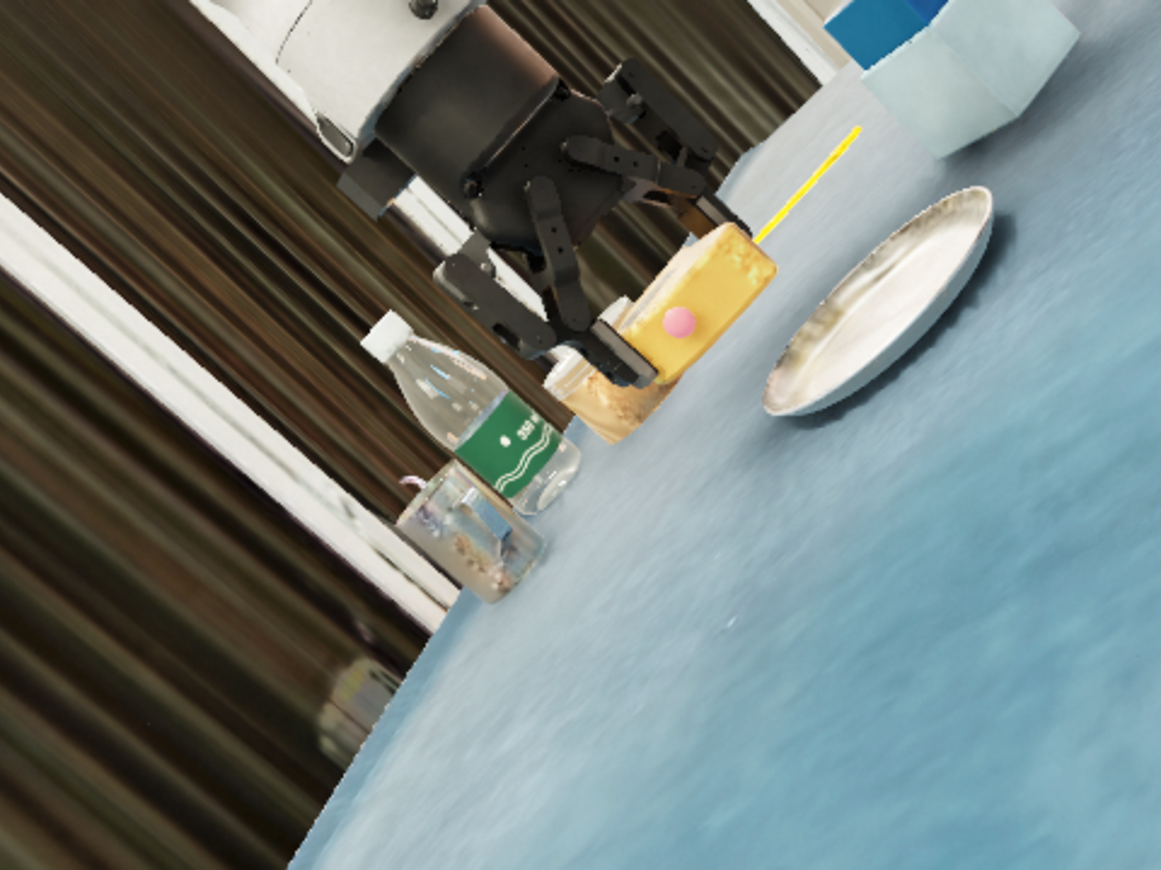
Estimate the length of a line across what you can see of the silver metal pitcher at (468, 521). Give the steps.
Physical span ≈ 5.4 cm
Opposite edges: (435, 559), (493, 493)
Apparent span = √((493 - 435)² + (559 - 493)²) = 88 px
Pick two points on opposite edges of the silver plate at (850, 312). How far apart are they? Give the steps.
Physical span ≈ 13.5 cm
Opposite edges: (775, 415), (992, 198)
Apparent span = √((992 - 775)² + (415 - 198)²) = 307 px
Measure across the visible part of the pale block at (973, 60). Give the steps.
Physical span ≈ 6.6 cm
Opposite edges: (936, 16), (1020, 114)
Apparent span = √((1020 - 936)² + (114 - 16)²) = 129 px
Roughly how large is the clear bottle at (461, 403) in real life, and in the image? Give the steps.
Physical span ≈ 14.8 cm
Opposite edges: (399, 348), (560, 491)
Apparent span = √((560 - 399)² + (491 - 348)²) = 215 px
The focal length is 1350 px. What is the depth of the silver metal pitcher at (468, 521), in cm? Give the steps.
Depth = focal length × physical span / apparent span = 1350 × 5.4 / 88 = 82.8 cm
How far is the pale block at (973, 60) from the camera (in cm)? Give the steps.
Depth = focal length × physical span / apparent span = 1350 × 6.6 / 129 = 69.1 cm
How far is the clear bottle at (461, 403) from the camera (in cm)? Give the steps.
Depth = focal length × physical span / apparent span = 1350 × 14.8 / 215 = 92.9 cm
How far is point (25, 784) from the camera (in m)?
0.78
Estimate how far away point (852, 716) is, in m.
0.38
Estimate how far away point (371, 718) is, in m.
0.94
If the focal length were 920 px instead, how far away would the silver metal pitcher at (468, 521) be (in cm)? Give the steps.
Depth = focal length × physical span / apparent span = 920 × 5.4 / 88 = 56.5 cm
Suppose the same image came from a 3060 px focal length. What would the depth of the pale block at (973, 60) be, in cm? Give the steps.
Depth = focal length × physical span / apparent span = 3060 × 6.6 / 129 = 156.6 cm
